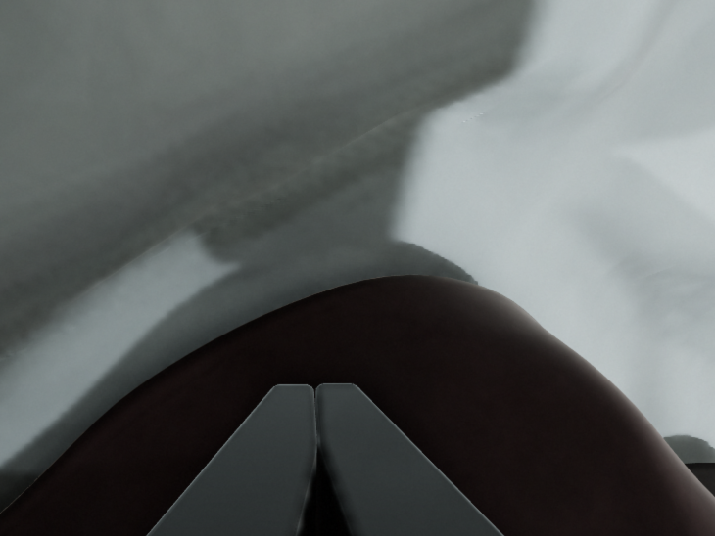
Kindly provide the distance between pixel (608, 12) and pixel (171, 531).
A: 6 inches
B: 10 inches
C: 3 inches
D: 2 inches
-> C
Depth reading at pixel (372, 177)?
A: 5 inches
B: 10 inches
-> A
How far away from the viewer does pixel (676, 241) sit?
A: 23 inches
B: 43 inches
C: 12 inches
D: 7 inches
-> D
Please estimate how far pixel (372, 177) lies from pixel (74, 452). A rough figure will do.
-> 2 inches
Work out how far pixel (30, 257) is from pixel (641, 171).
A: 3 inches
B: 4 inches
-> B
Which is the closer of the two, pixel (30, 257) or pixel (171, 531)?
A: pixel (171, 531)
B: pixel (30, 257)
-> A
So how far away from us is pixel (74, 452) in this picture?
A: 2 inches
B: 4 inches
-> B
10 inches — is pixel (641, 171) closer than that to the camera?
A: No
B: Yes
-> B
